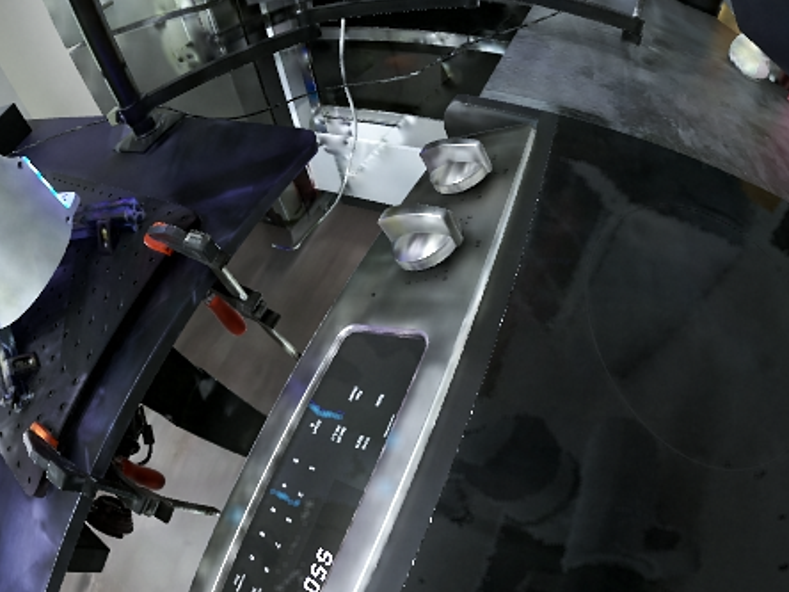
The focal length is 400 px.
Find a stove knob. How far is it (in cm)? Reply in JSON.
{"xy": [432, 240], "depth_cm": 25.4}
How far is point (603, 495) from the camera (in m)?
0.172
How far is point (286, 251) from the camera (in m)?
1.465
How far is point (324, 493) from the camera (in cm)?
20.6
